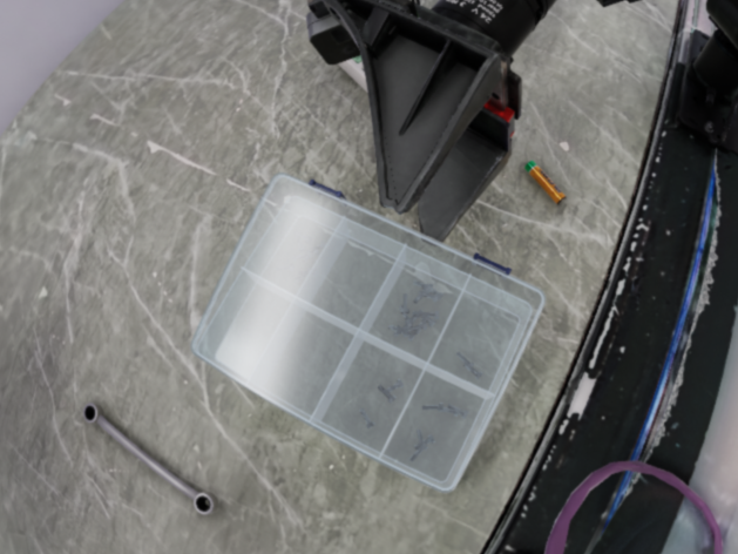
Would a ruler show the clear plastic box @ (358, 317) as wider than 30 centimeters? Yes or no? no
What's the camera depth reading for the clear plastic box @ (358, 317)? approx. 26.5 centimeters
